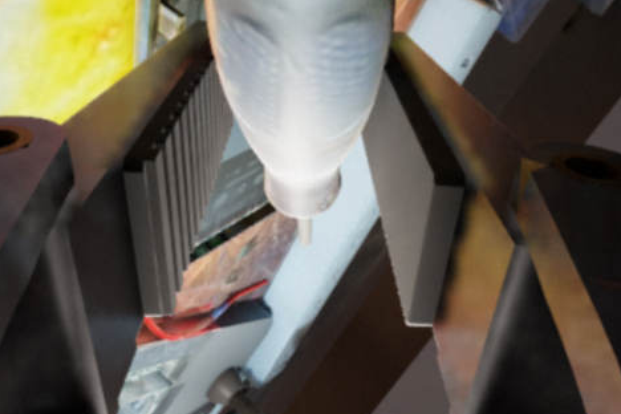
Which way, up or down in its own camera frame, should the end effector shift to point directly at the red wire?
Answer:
down
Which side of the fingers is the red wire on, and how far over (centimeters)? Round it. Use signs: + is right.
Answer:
-4
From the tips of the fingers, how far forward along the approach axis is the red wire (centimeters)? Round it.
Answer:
16
